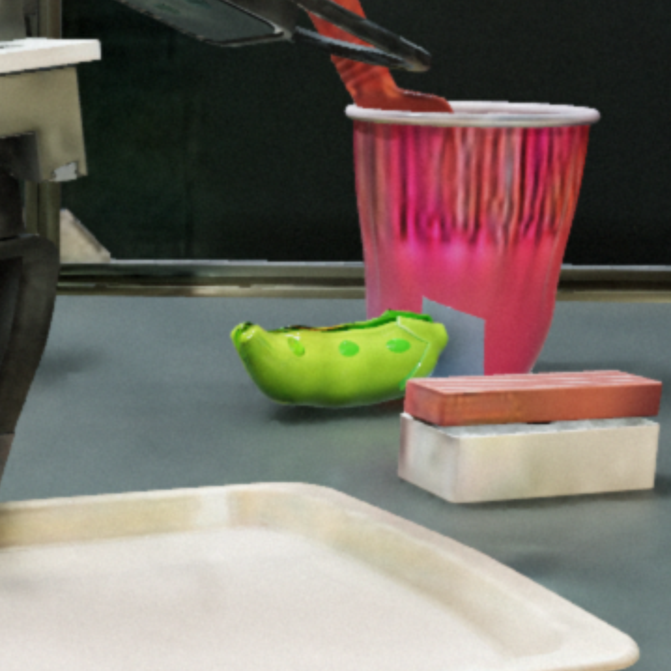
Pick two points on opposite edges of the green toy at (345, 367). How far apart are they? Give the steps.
Actual size ≈ 2.8 cm
Opposite edges: (343, 331), (348, 407)
Apparent size = √((348 - 343)² + (407 - 331)²) = 76 px
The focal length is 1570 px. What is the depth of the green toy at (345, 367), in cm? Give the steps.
Distance from the camera = focal length · actual size / apparent size = 1570 · 2.8 / 76 = 57.8 cm
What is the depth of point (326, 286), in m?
0.902
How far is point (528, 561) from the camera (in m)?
0.402
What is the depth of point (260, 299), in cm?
88.8
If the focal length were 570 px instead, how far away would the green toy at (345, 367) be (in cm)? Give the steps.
Distance from the camera = focal length · actual size / apparent size = 570 · 2.8 / 76 = 21.0 cm
